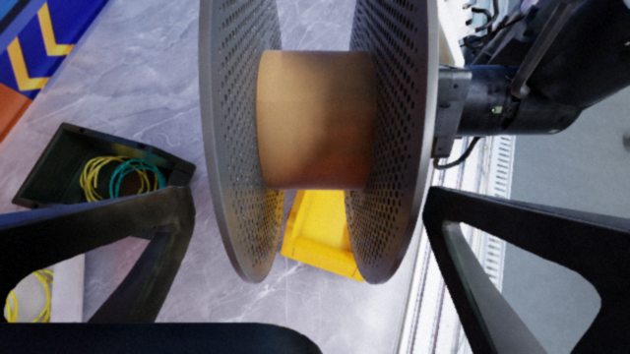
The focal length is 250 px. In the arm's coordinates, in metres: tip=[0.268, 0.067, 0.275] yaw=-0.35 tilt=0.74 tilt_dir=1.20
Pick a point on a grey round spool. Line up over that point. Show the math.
Grey round spool: pixel (262, 154)
Going straight down, the gripper lands at: (311, 240)
Offset right in the image ≈ -0.025 m
Offset up in the image ≈ 0.030 m
Image right, in the arm's axes = (cos(yaw), sin(yaw)) = (cos(-0.35), sin(-0.35)) = (0.939, -0.343)
Image up, in the arm's axes = (-sin(yaw), cos(yaw)) = (0.343, 0.939)
Move = offset right × image right + offset up × image up = -0.025 × (0.939, -0.343) + 0.030 × (0.343, 0.939) = (-0.013, 0.037) m
Target = tip + move = (0.268, 0.067) + (-0.013, 0.037) = (0.255, 0.104) m
Distance to move = √((-0.013)² + 0.037²) = 0.039 m
Lined up to begin with (within 0.02 m)? 0.039 ≥ 0.02, so no
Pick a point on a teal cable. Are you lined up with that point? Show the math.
Teal cable: pixel (160, 177)
Going straight down, the gripper lands at: (311, 240)
Offset right in the image ≈ -0.222 m
Offset up in the image ≈ 0.088 m
Image right, in the arm's axes = (cos(yaw), sin(yaw)) = (cos(-0.35), sin(-0.35)) = (0.939, -0.343)
Image up, in the arm's axes = (-sin(yaw), cos(yaw)) = (0.343, 0.939)
Move = offset right × image right + offset up × image up = -0.222 × (0.939, -0.343) + 0.088 × (0.343, 0.939) = (-0.178, 0.159) m
Target = tip + move = (0.268, 0.067) + (-0.178, 0.159) = (0.090, 0.226) m
Distance to move = √((-0.178)² + 0.159²) = 0.239 m
Lined up (within 0.02 m)? 0.239 ≥ 0.02, so no
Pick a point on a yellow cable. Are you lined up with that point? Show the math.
Yellow cable: pixel (88, 186)
Going straight down, the gripper lands at: (311, 240)
Offset right in the image ≈ -0.309 m
Offset up in the image ≈ 0.070 m
Image right, in the arm's axes = (cos(yaw), sin(yaw)) = (cos(-0.35), sin(-0.35)) = (0.939, -0.343)
Image up, in the arm's axes = (-sin(yaw), cos(yaw)) = (0.343, 0.939)
Move = offset right × image right + offset up × image up = -0.309 × (0.939, -0.343) + 0.070 × (0.343, 0.939) = (-0.266, 0.172) m
Target = tip + move = (0.268, 0.067) + (-0.266, 0.172) = (0.002, 0.239) m
Distance to move = √((-0.266)² + 0.172²) = 0.317 m
Lined up (within 0.02 m)? 0.317 ≥ 0.02, so no
